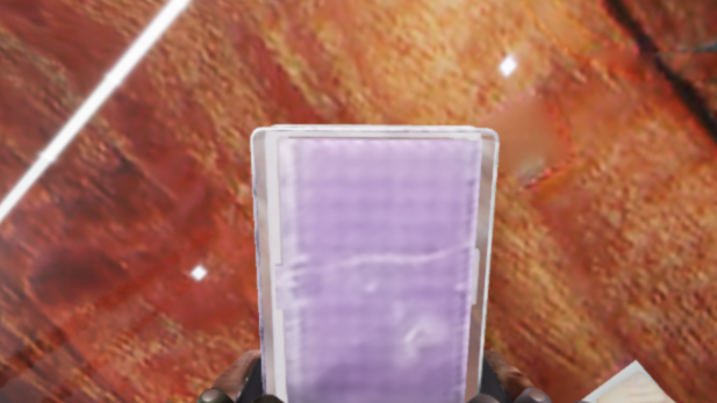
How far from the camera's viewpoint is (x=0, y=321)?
0.688ft

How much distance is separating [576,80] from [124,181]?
0.772ft

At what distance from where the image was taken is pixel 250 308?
0.206 meters

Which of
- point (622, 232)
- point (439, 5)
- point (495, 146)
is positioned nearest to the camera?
point (495, 146)

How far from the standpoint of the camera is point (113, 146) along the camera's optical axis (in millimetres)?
190

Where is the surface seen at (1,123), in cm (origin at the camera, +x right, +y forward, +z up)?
(-18.1, 18.8, 4.0)

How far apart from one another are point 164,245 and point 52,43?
0.112 m

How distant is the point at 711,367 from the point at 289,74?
11.24 inches

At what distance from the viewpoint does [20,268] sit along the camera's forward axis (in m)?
0.203

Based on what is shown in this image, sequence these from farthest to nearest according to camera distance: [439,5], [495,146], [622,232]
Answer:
1. [622,232]
2. [439,5]
3. [495,146]

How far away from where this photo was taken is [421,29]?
17.6 cm

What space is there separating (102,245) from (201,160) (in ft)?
0.240

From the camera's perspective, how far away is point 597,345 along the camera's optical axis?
8.15 inches

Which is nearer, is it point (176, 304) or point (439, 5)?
point (439, 5)

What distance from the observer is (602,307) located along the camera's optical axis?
20.3 cm

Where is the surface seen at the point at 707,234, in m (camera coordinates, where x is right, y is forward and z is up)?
(0.186, 0.194, -0.017)

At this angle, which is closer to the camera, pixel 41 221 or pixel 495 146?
pixel 495 146

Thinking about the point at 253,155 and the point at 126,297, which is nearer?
the point at 253,155

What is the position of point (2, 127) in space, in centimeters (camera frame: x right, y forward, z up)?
(-18.1, 18.9, 3.8)

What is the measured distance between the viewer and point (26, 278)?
0.204m

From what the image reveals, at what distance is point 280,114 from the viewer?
0.185 meters

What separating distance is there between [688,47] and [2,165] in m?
0.348
